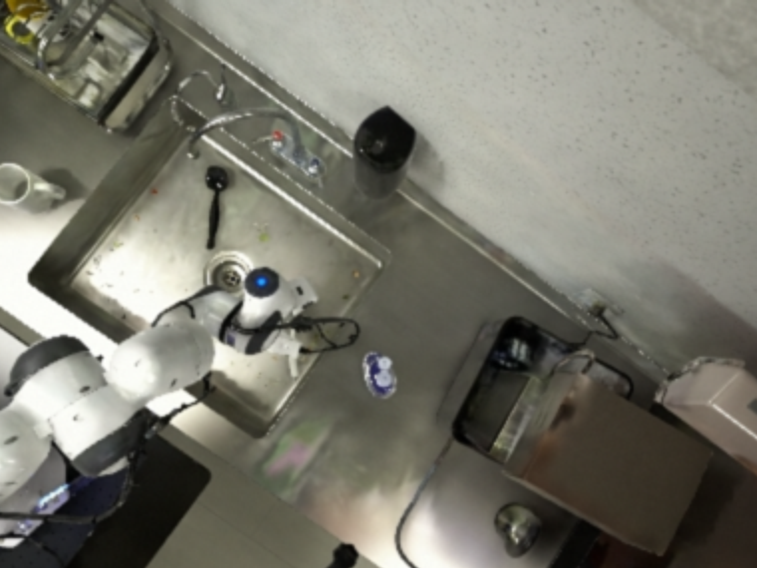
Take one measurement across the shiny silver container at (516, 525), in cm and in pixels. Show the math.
Physical size ≈ 8.7 cm
Opposite edges: (504, 539), (531, 512)
Size in the image = √((531 − 504)² + (539 − 512)²) = 38 px
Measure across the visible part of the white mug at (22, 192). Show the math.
Physical size ≈ 8.1 cm
Opposite edges: (15, 208), (32, 173)
Size in the image = √((32 − 15)² + (208 − 173)²) = 39 px
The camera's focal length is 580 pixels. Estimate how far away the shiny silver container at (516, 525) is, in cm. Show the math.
Depth = focal length × physical size / size in the image = 580 × 8.7 / 38 = 132.8 cm
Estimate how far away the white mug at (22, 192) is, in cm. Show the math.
Depth = focal length × physical size / size in the image = 580 × 8.1 / 39 = 120.5 cm
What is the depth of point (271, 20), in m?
1.008
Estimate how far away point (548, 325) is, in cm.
141.8
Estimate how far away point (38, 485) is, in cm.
114.3
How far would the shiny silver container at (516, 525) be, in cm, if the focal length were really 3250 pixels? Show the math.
Depth = focal length × physical size / size in the image = 3250 × 8.7 / 38 = 744.1 cm
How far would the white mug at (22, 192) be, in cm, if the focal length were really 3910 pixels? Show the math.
Depth = focal length × physical size / size in the image = 3910 × 8.1 / 39 = 812.1 cm
